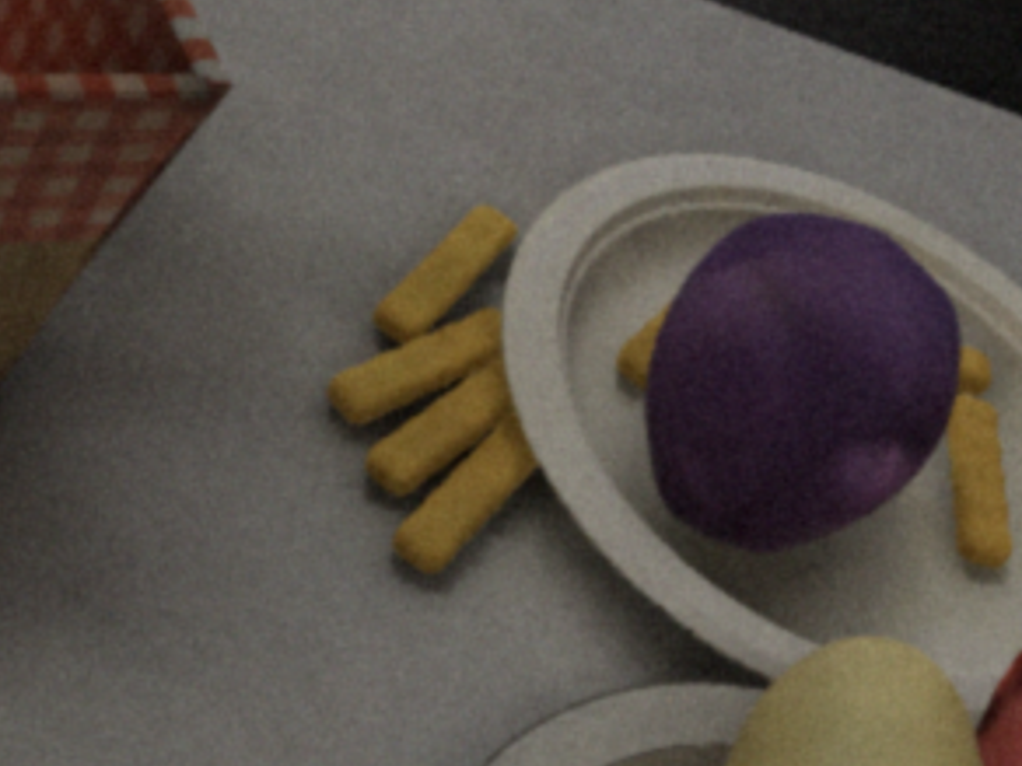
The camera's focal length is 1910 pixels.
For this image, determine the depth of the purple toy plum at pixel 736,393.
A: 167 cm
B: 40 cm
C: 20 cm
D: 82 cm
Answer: B
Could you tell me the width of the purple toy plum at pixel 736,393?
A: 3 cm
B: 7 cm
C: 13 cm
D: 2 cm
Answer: B
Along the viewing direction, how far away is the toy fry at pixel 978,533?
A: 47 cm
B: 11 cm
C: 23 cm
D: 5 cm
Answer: A
